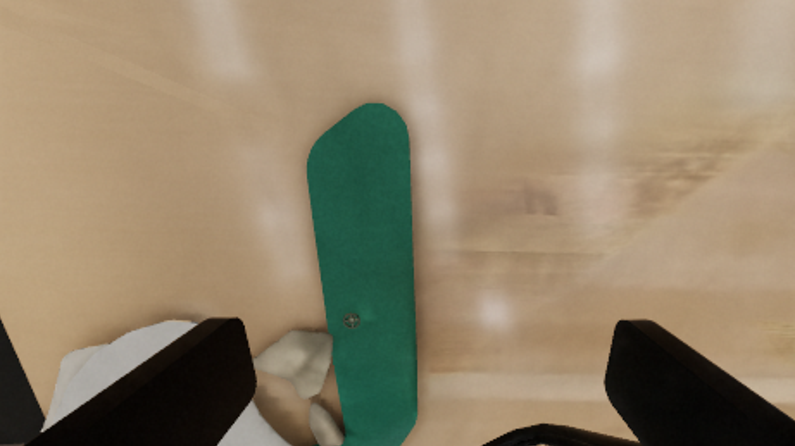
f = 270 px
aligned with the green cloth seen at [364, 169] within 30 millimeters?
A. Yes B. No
B. No
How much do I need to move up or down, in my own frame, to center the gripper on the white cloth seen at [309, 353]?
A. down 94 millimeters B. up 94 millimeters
A. down 94 millimeters
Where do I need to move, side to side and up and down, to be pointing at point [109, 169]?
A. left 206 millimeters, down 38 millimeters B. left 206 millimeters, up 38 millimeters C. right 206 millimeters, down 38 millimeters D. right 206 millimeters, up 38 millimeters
B. left 206 millimeters, up 38 millimeters
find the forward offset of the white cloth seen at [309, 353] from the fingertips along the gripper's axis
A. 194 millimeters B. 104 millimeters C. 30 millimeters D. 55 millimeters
B. 104 millimeters
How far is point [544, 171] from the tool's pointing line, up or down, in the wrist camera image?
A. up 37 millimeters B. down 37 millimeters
A. up 37 millimeters
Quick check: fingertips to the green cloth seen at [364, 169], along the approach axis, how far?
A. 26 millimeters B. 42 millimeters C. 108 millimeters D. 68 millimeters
C. 108 millimeters
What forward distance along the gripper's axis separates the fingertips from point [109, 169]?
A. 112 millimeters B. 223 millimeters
A. 112 millimeters
